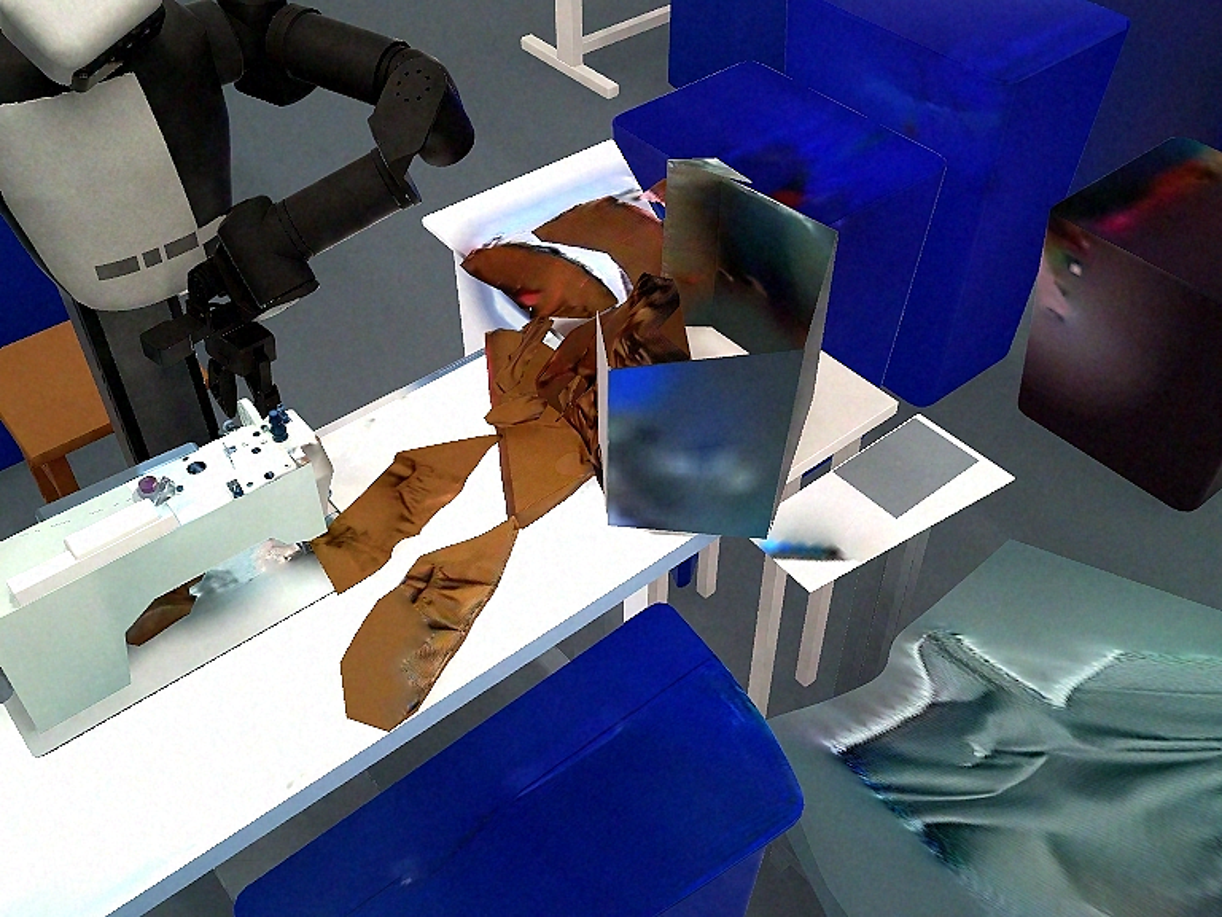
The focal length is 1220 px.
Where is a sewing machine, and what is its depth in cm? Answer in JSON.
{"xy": [54, 608], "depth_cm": 135.9}
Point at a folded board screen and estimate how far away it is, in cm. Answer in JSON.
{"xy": [758, 265], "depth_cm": 183.3}
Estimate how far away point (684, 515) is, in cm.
164.4
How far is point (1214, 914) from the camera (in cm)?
161.8
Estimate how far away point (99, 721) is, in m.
1.462
